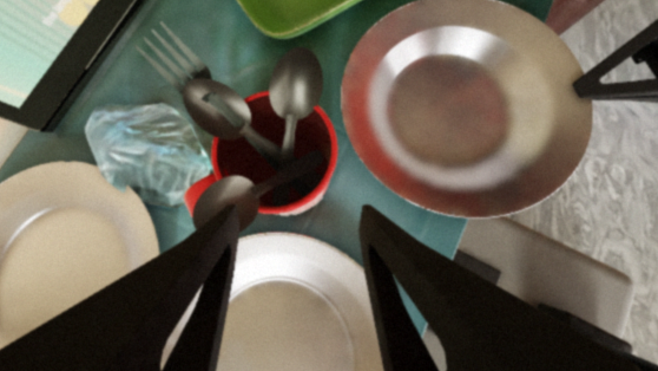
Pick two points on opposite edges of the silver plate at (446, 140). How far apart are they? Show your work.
Actual span: about 20.9 cm
Edges: (341, 106), (593, 106)
Apparent span = 593 - 341 = 252 px
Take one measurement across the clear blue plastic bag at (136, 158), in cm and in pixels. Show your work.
Actual span: about 9.2 cm
Edges: (112, 185), (179, 113)
Apparent span = sqrt((179 - 112)^2 + (185 - 113)^2) = 98 px
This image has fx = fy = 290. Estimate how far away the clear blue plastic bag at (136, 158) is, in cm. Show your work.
Depth = focal length * actual span / apparent span = 290 * 9.2 / 98 = 27.2 cm
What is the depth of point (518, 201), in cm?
23.1
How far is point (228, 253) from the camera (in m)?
0.100
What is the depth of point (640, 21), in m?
0.996
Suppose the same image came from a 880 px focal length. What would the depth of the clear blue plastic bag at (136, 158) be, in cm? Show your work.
Depth = focal length * actual span / apparent span = 880 * 9.2 / 98 = 82.6 cm
